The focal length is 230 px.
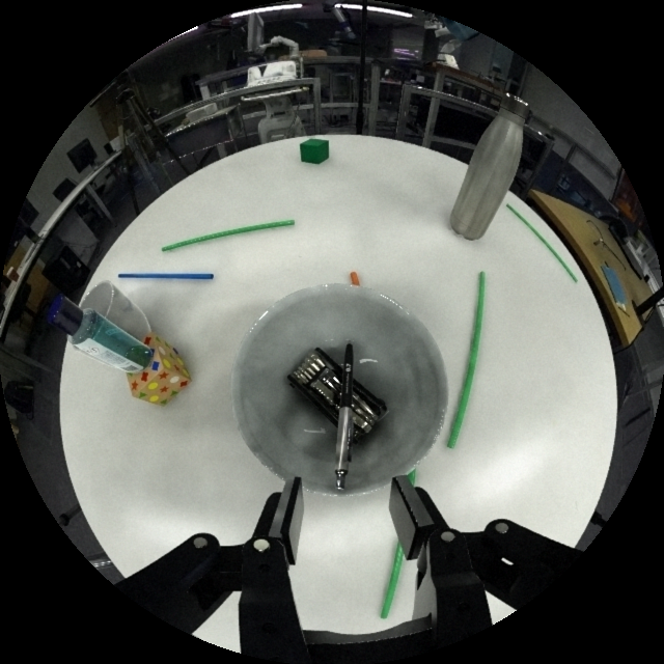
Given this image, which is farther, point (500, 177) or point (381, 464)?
point (500, 177)

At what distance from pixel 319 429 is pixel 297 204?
1.147ft

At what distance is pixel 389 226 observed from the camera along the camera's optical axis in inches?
12.91

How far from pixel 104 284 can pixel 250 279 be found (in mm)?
204

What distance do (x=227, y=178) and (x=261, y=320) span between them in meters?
0.475

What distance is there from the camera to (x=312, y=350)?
0.735ft

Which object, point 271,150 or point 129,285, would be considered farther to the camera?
point 271,150

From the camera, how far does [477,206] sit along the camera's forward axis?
0.843 ft

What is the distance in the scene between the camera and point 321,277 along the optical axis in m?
0.285

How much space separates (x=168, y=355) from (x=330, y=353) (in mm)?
178

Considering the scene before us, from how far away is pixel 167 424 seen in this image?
0.206 metres

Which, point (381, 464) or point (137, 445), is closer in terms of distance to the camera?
point (381, 464)

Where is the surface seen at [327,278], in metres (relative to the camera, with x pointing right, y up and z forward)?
(-0.006, 0.067, 0.284)

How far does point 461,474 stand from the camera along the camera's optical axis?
7.21 inches

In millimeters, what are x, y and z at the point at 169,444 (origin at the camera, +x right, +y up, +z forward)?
(-186, -129, 196)

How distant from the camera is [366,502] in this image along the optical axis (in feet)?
0.583

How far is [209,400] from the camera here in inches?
8.67
